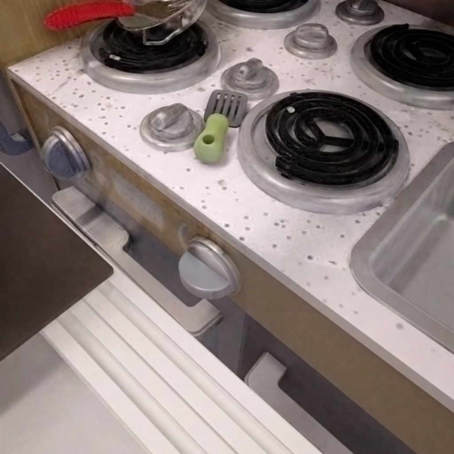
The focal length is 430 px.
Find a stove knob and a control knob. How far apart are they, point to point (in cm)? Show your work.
Stove knob: at (256, 77), depth ≈ 38.6 cm
Control knob: at (213, 277), depth ≈ 32.9 cm
Offset in the image plane ≈ 17.6 cm
Depth offset = 38.6 - 32.9 = 5.7 cm
Straight-line distance = √(offset in the image plane² + depth offset²) = √(17.6² + 5.7²) = 18.5 cm
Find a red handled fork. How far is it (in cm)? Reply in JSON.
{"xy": [62, 19], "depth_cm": 38.2}
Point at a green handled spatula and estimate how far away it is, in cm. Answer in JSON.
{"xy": [216, 131], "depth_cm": 32.6}
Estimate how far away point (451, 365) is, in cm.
23.9
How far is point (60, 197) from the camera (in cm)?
48.1
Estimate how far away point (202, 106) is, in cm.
37.7
